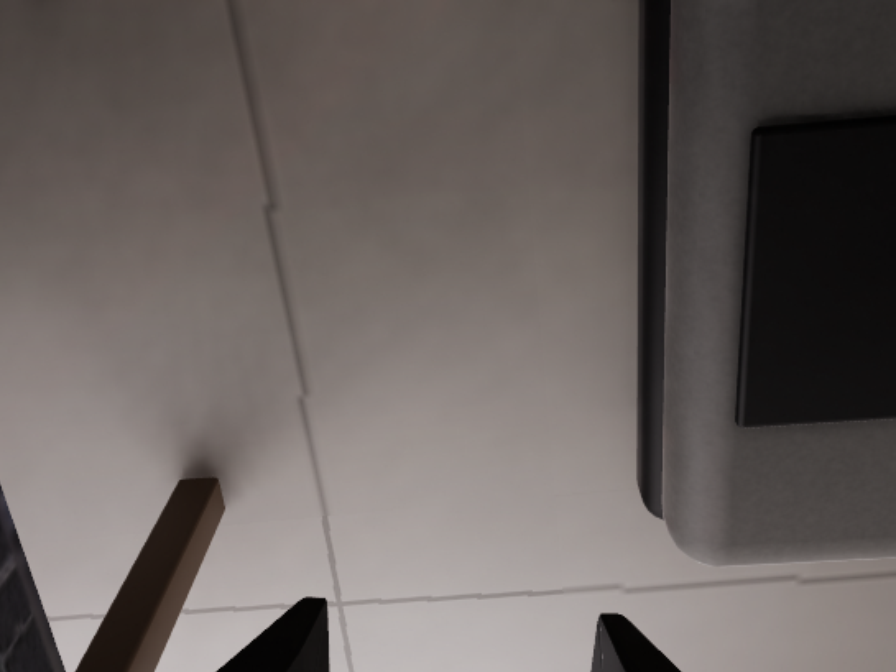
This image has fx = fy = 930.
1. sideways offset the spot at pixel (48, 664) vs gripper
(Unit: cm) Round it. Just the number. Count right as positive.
-21
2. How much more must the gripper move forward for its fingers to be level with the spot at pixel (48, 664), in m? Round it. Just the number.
0.26
